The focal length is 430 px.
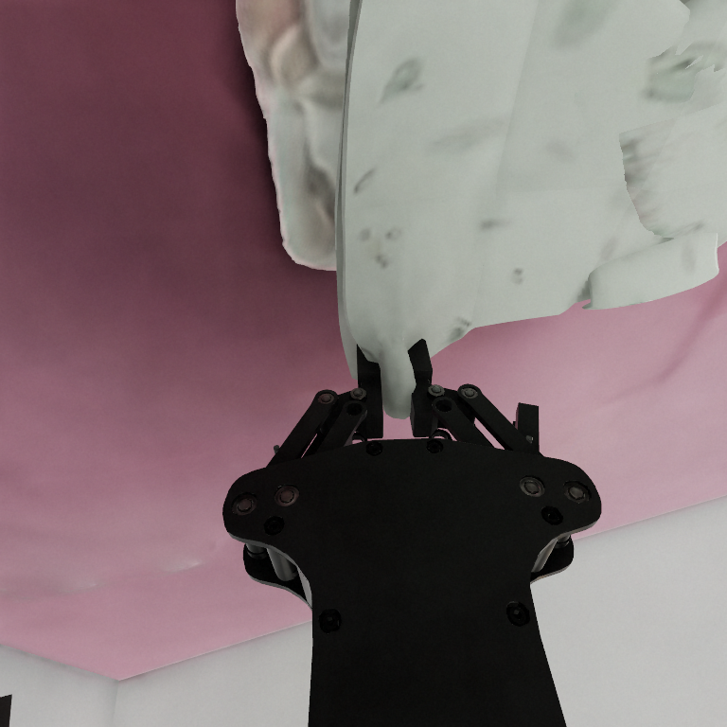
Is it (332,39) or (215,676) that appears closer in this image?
(332,39)

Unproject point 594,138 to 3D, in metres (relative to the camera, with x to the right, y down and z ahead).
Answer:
(0.069, -0.067, 0.130)

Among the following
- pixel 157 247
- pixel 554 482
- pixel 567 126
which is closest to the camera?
pixel 554 482

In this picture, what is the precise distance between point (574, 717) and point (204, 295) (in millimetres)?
690

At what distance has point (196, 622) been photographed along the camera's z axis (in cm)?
56.5

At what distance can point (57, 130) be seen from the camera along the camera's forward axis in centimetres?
16.7

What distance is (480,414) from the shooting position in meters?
0.129

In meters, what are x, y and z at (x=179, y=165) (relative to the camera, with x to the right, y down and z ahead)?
(-0.079, -0.085, 0.186)

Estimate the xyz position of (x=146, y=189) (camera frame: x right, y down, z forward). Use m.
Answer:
(-0.095, -0.076, 0.190)

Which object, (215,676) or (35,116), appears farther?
(215,676)

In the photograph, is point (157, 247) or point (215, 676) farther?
point (215, 676)

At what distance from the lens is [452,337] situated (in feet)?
0.569

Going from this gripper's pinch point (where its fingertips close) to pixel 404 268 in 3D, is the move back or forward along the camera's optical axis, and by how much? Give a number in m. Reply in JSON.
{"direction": "back", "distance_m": 0.023}

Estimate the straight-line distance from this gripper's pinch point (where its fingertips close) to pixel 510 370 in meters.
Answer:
0.209

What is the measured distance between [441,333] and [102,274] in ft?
0.546

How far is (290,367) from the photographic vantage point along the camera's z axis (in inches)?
11.22

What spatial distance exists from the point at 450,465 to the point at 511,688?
47 millimetres

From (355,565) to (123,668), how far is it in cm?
74.7

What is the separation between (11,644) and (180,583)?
20.2 centimetres

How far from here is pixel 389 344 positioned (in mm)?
141

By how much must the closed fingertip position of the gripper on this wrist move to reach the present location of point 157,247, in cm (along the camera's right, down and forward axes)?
(-10.9, -5.3, 4.5)

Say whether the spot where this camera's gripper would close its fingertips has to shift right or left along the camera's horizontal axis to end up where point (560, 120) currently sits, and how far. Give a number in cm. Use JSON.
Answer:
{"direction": "right", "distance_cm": 4.7}

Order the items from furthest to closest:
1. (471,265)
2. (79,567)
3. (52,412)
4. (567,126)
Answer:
1. (79,567)
2. (52,412)
3. (471,265)
4. (567,126)

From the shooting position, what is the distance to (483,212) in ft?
0.475

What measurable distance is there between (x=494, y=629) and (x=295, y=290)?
19.6cm

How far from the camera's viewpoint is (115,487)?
1.080 feet

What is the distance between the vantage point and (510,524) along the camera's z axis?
0.099 metres
